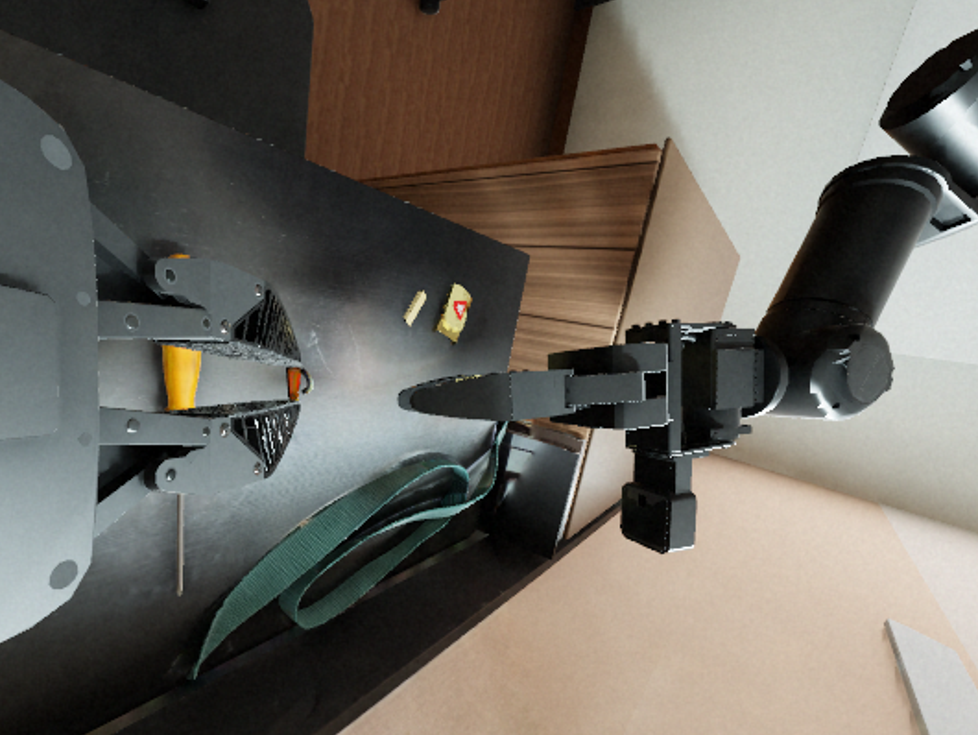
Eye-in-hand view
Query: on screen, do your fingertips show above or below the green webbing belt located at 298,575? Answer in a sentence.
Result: In the image, the fingertips are above the green webbing belt located at 298,575.
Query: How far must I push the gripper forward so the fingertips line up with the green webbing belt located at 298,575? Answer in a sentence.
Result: The approach depth from the fingertips to the green webbing belt located at 298,575 is about 13.5 cm.
